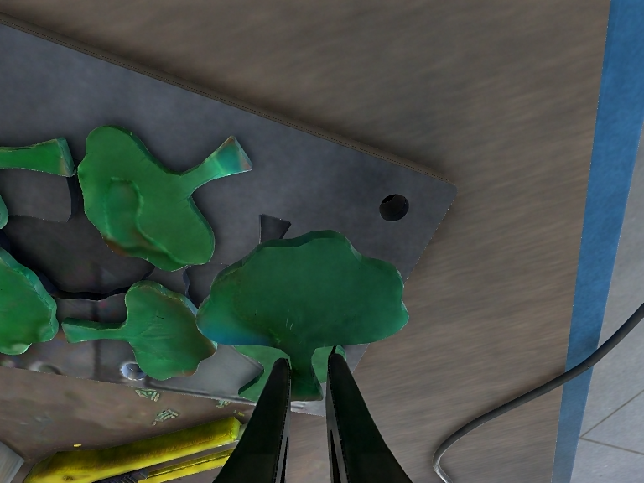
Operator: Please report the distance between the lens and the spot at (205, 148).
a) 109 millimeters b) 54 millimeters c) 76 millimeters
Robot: a
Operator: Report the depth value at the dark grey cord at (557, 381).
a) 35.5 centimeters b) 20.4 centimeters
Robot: b
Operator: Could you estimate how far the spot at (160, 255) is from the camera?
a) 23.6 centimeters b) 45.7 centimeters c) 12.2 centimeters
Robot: c
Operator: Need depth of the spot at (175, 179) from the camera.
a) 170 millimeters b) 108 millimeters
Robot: b
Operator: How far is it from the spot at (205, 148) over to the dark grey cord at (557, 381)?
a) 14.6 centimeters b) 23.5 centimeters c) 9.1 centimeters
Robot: b
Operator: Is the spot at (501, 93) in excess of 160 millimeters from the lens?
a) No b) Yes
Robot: a
